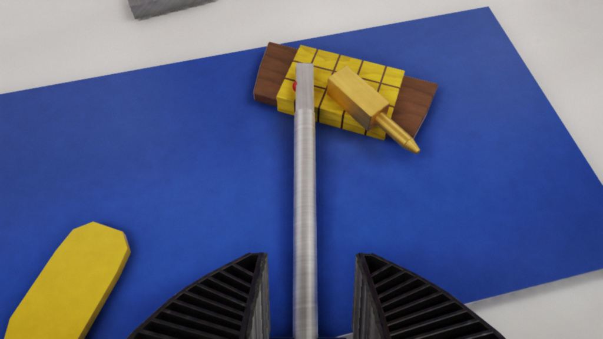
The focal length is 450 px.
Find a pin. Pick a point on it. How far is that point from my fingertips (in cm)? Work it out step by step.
Where the fingertips would meet: pixel (311, 295), depth: about 12.7 cm
Pin: pixel (343, 82), depth: about 17.1 cm
Ahead = object depth - fingertip depth = 17.1 - 12.7 = 4.4 cm
Right of the fingertips: about 1.3 cm
Down from the fingertips: about -6.9 cm
Distance = sqrt(ahead^2 + right^2 + down^2) = sqrt(4.4^2 + 1.3^2 + (-6.9)^2) = 8.3 cm
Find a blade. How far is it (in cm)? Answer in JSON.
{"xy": [95, 259], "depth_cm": 15.3}
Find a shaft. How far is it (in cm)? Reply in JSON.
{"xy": [303, 283], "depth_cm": 14.4}
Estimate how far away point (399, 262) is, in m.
0.157
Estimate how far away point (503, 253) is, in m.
0.158
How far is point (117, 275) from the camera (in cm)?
15.2
